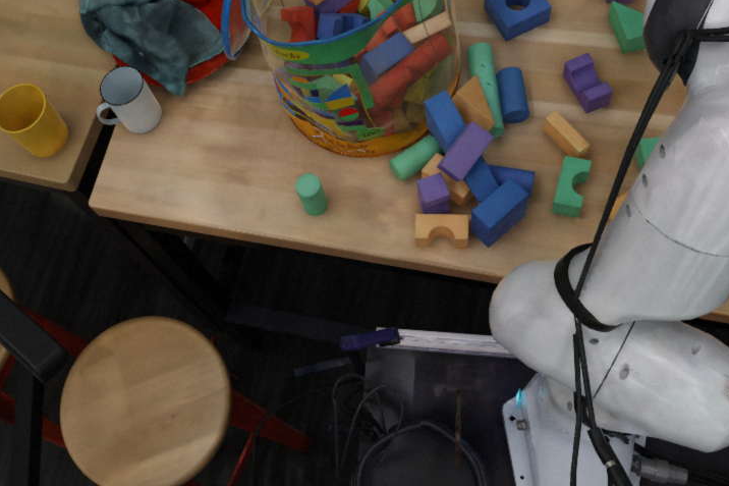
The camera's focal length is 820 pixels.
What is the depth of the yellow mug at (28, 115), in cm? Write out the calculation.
Actual span ~ 12.8 cm
Endpoints: (0, 95), (65, 142)
Apparent span = sqrt((65 - 0)**2 + (142 - 95)**2) = 80 px
Depth = focal length * actual span / apparent span = 820 * 12.8 / 80 = 131.2 cm
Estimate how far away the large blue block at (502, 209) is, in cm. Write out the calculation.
Actual span ~ 10.0 cm
Endpoints: (474, 234), (525, 190)
Apparent span = sqrt((525 - 474)**2 + (234 - 190)**2) = 67 px
Depth = focal length * actual span / apparent span = 820 * 10.0 / 67 = 122.4 cm
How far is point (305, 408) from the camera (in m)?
2.192
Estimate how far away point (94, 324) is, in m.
2.392
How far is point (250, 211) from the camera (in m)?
1.288
